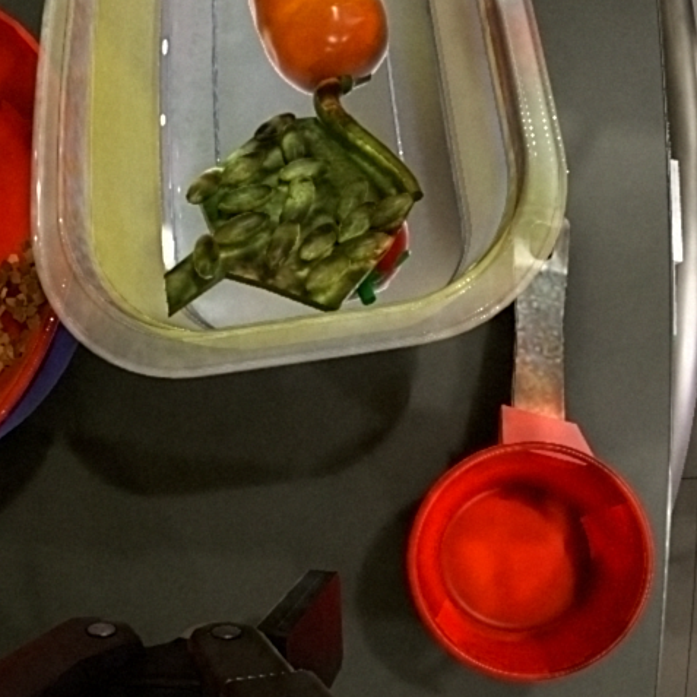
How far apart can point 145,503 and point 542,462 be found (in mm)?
121

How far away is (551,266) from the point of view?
0.630 ft

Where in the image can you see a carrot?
[326, 28]

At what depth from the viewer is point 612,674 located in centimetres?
19.4

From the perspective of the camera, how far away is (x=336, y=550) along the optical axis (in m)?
0.202

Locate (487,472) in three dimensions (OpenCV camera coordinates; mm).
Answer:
(37, 34, 181)

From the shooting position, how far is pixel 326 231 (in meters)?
0.158

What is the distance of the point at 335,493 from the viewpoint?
0.203m

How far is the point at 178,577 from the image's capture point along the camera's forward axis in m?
0.204

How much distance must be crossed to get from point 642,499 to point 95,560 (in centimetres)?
17.5

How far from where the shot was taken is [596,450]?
0.199m

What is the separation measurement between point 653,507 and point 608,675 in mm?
59

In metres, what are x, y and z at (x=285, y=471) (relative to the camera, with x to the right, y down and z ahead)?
(-0.020, 0.037, 0.204)

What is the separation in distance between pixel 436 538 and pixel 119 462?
10.0 cm

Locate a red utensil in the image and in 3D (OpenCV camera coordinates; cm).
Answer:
(536, 504), at (5.4, 4.8, 19.5)

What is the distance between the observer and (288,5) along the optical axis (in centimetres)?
17.7
